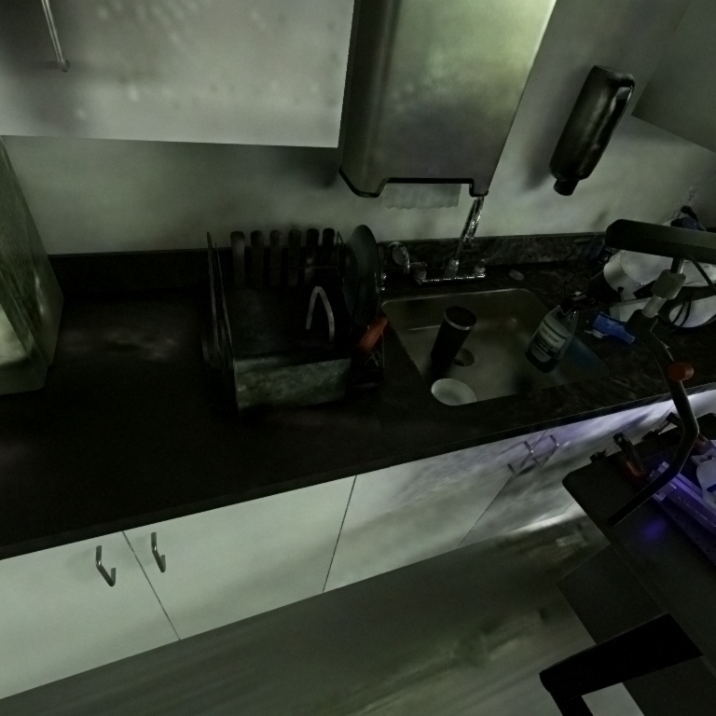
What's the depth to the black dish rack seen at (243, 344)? about 0.976 m
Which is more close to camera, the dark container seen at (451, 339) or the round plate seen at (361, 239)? the round plate
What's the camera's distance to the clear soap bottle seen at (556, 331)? about 1.147 m
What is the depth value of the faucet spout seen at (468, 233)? about 1.059 m
